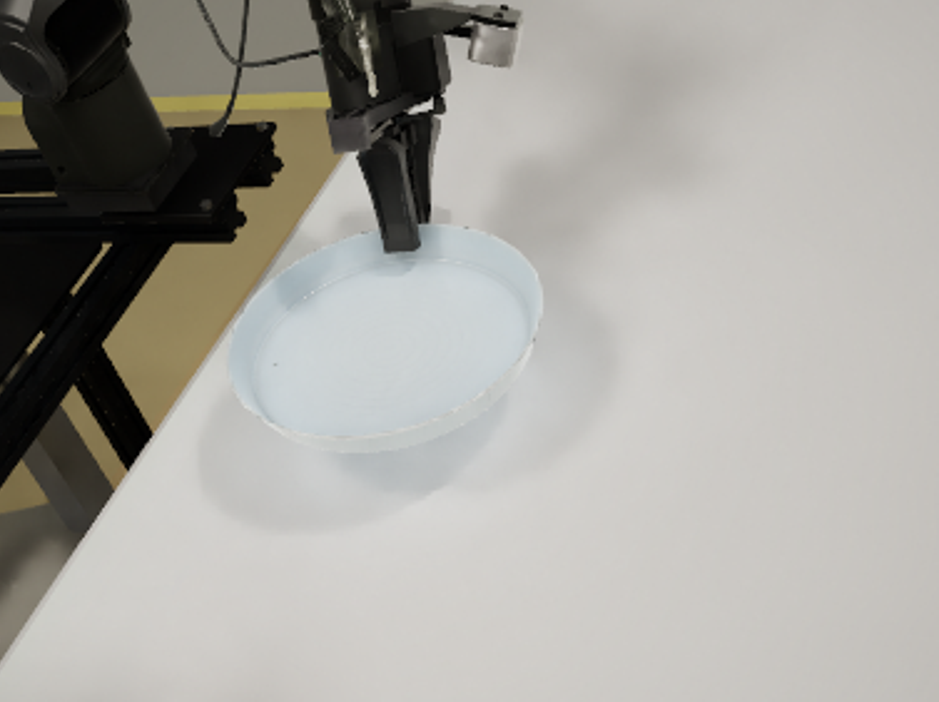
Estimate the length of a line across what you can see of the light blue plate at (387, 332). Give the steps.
Actual size ≈ 18.0 cm
Edges: (231, 390), (542, 287)
Size in pixels = √((542 − 231)² + (390 − 287)²) = 328 px
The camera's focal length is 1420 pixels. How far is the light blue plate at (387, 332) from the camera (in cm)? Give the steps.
Depth = focal length × actual size / size in pixels = 1420 × 18.0 / 328 = 77.9 cm
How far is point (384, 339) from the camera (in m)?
0.80
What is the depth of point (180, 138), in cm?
111.5
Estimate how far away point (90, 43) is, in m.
1.03
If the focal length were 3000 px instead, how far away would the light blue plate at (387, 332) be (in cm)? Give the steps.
Depth = focal length × actual size / size in pixels = 3000 × 18.0 / 328 = 164.6 cm
